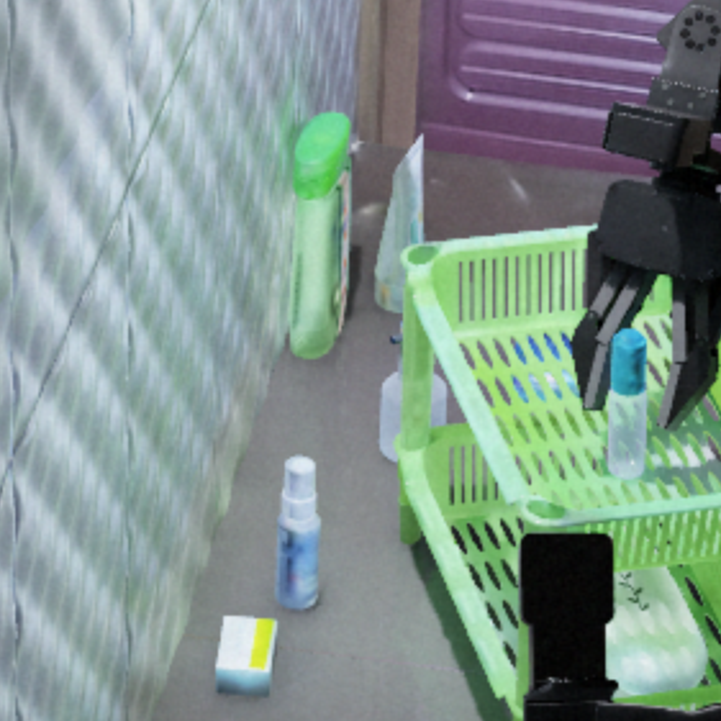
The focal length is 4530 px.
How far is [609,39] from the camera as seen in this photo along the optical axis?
3248mm

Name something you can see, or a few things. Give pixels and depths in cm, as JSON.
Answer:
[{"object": "green lotion bottle", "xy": [319, 216], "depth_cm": 295.3}]

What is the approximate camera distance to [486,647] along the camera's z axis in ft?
8.692

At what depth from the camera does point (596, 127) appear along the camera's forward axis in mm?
3290

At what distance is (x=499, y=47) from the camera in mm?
3270

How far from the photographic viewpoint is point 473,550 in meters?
2.802

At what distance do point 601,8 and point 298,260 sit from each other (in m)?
0.388

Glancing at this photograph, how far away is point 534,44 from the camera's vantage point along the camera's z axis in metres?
3.262

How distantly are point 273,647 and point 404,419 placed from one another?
0.567ft

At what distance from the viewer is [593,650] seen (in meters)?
2.162

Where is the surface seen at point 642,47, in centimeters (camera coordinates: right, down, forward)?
(20.3, -22.5, 324.7)

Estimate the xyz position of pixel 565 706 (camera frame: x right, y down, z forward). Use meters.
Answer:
(0.095, 0.160, 2.089)

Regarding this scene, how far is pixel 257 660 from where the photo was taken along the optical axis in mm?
2702
